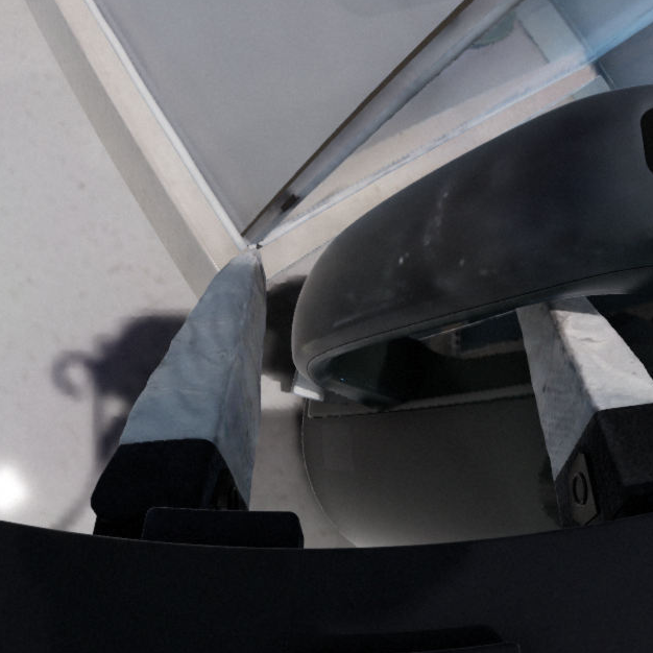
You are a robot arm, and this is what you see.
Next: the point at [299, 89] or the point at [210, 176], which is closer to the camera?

The point at [299, 89]

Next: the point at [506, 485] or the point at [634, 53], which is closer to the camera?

The point at [506, 485]

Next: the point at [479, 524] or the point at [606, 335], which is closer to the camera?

The point at [606, 335]

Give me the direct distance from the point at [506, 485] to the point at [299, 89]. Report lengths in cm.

12.5 cm

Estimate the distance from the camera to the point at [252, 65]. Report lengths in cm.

14.9 cm

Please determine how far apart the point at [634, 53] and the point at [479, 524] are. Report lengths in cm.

44.5 cm

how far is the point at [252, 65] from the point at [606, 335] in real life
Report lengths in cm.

12.6 cm

